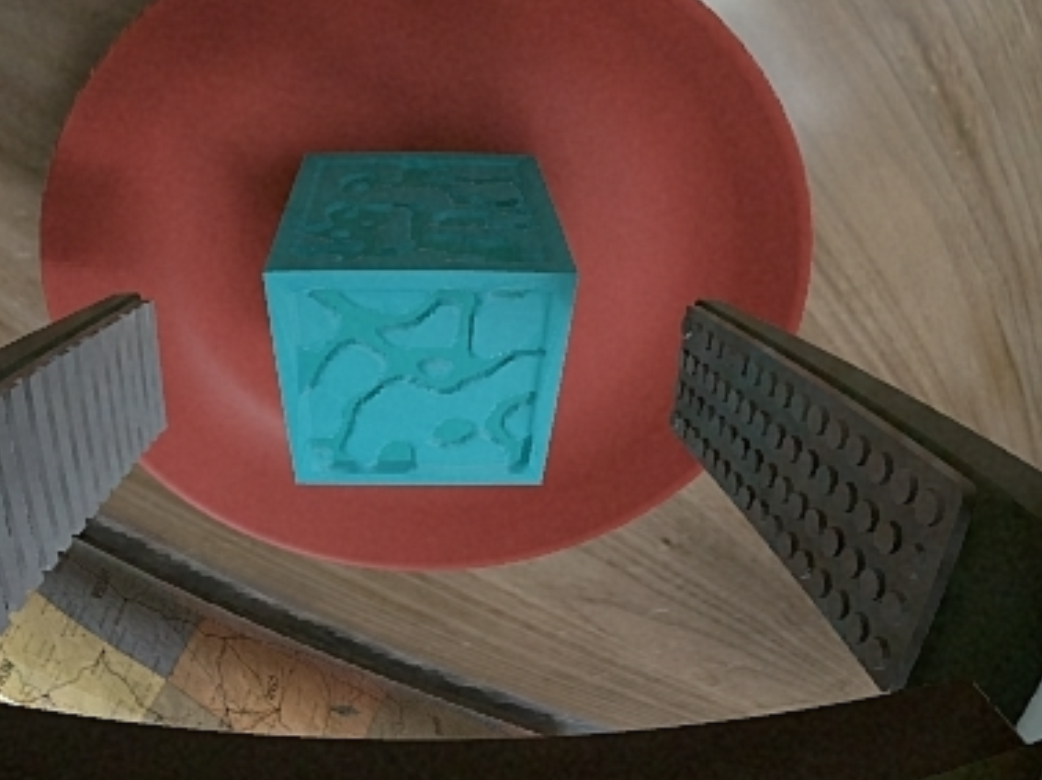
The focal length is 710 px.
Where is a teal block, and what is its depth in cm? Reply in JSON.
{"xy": [434, 252], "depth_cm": 11.5}
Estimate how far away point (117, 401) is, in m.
0.091
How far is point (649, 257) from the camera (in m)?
0.164
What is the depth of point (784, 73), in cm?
13.3
